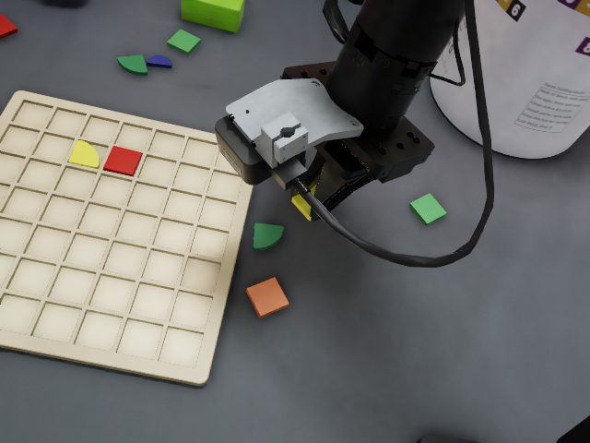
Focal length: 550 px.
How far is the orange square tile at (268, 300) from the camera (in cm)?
44.4
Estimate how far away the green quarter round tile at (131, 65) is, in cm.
50.8
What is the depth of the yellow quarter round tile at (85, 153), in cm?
46.5
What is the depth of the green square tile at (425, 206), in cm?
51.1
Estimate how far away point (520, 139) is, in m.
0.537
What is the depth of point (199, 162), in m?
0.484
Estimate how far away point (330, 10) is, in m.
0.343
